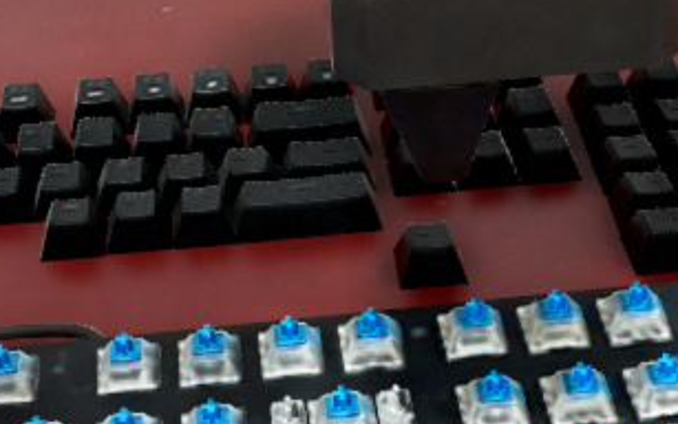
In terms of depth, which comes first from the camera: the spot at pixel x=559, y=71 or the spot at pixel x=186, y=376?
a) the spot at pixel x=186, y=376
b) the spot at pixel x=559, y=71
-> b
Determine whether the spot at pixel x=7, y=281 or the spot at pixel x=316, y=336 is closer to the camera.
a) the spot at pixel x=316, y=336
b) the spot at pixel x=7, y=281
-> a
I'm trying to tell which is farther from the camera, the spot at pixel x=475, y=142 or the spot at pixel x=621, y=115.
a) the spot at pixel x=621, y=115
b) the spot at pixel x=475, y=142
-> a
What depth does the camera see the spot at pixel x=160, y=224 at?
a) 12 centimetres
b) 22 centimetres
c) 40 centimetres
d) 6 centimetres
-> c
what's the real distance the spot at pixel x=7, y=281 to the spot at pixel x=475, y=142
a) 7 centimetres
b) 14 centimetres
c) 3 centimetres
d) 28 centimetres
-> b
